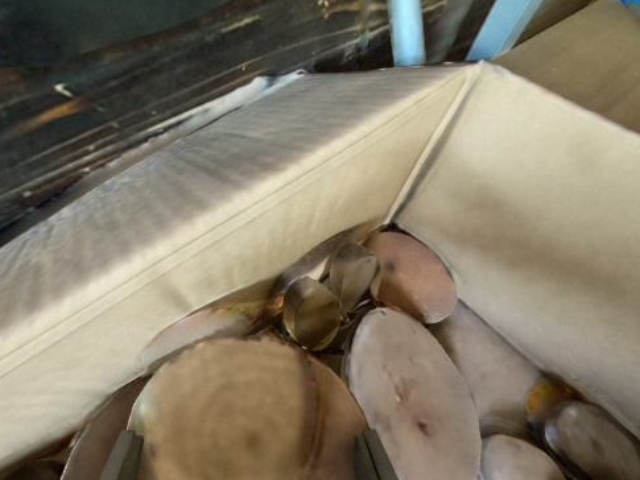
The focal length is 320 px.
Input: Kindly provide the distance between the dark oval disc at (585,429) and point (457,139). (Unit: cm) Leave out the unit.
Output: 16.5
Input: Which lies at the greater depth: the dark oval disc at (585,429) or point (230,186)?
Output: dark oval disc at (585,429)
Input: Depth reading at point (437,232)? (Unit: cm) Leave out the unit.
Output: 23.4
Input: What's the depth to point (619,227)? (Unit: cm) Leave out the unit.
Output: 16.3
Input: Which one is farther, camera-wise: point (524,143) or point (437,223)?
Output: point (437,223)
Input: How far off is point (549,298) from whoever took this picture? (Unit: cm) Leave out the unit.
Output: 21.0
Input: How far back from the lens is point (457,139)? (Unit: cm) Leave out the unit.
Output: 18.3
